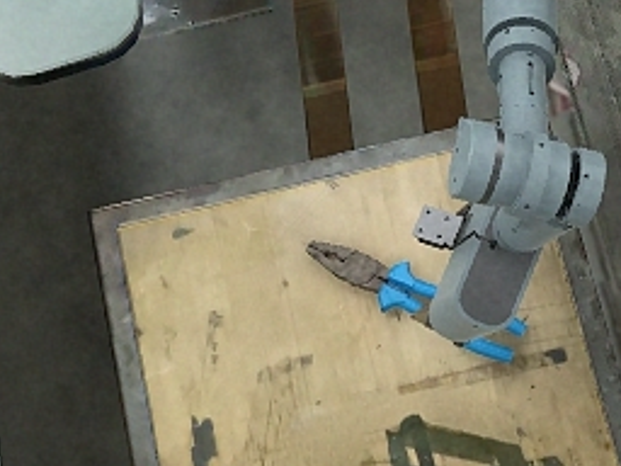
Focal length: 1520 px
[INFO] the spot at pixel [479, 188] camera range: 1.0 m.
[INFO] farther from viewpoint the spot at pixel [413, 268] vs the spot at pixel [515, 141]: The spot at pixel [413, 268].
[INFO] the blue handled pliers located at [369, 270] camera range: 1.4 m.
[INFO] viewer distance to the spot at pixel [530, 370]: 1.4 m.
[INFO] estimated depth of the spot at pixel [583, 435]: 1.3 m.
